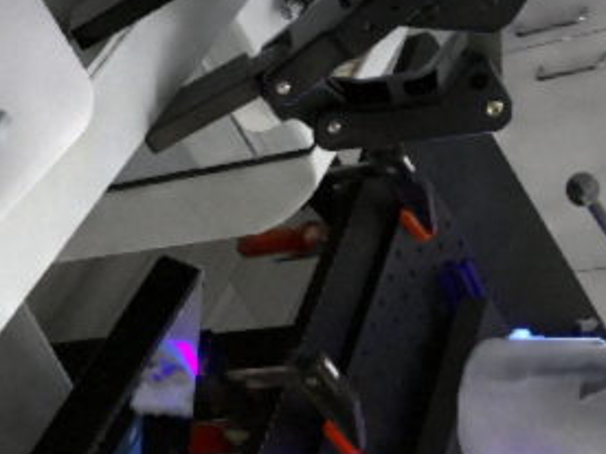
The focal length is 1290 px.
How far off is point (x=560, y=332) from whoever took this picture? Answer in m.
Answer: About 1.32 metres from the camera.
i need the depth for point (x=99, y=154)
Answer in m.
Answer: Approximately 0.36 metres.
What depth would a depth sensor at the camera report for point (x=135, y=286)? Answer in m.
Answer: I'd say 1.91 metres.
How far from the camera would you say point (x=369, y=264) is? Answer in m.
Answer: Close to 1.04 metres.
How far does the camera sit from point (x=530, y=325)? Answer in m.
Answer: I'd estimate 1.27 metres.
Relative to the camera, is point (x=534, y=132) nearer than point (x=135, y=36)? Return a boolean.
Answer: False
